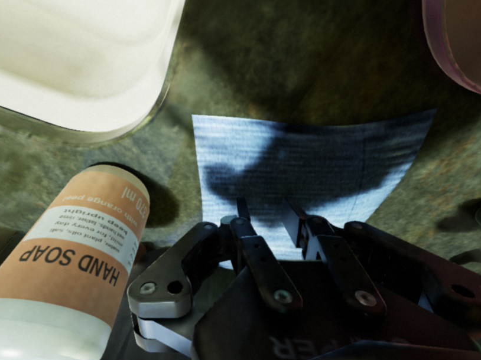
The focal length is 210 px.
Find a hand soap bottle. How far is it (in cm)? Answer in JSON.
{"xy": [36, 322], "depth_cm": 8.7}
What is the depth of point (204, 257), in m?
0.120
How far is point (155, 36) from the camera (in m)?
0.260
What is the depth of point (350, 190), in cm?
17.3
